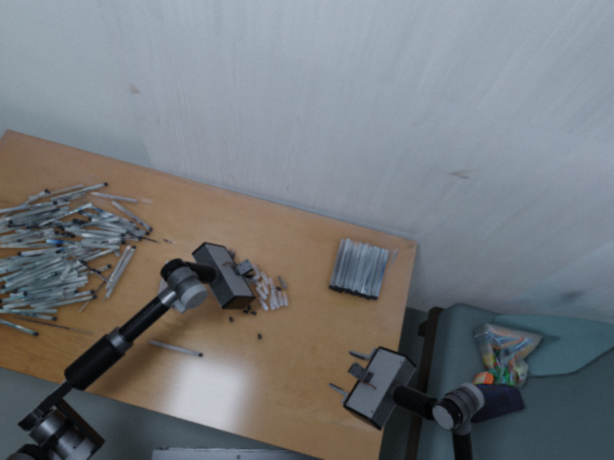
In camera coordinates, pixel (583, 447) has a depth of 152 centimeters.
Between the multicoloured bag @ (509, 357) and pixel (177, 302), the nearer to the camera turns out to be pixel (177, 302).
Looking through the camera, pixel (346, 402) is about 100 centimeters away.
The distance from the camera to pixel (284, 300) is 123 centimeters.
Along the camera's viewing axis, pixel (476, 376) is 154 centimeters out.
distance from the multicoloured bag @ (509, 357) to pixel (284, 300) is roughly 76 centimeters
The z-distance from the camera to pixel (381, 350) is 104 centimeters.
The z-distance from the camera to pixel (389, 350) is 103 centimeters.
